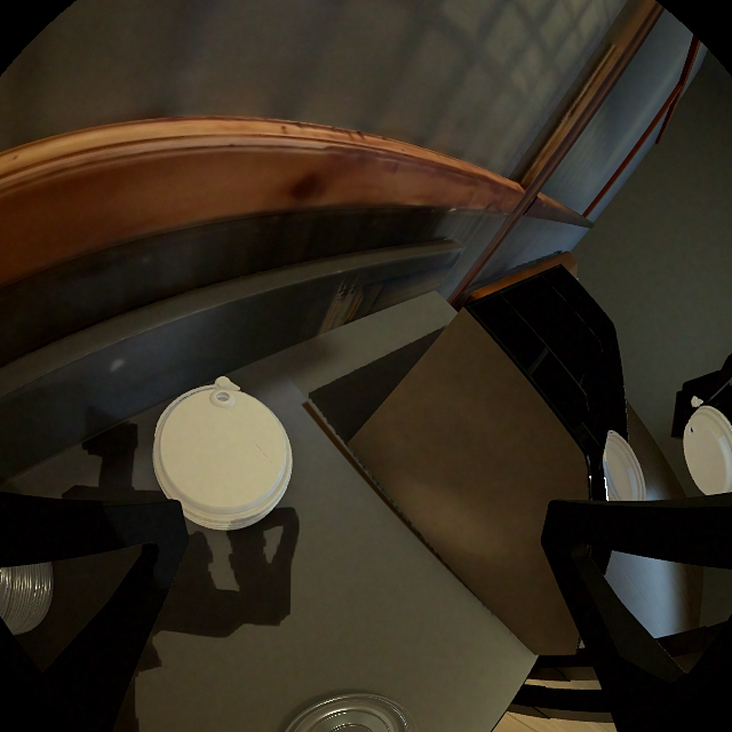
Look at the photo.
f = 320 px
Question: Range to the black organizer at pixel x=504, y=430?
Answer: 14.6 cm

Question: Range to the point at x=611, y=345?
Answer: 28.3 cm

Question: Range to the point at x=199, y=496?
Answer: 14.8 cm

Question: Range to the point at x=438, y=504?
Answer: 19.9 cm

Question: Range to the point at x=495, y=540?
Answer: 17.2 cm

